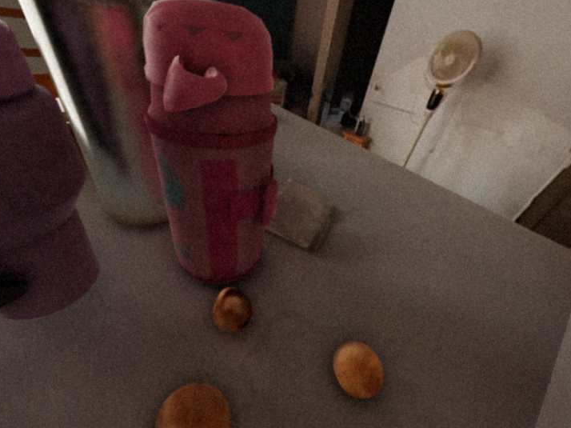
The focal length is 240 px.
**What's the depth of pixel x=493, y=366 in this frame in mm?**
Roughly 200 mm.

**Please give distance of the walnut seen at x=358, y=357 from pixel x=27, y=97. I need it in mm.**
Roughly 238 mm.

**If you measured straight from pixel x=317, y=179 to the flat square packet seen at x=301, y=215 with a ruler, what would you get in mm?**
Roughly 140 mm.

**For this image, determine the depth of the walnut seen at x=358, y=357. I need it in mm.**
Roughly 169 mm.

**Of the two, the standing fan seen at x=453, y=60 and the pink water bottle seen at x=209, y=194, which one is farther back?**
The standing fan.

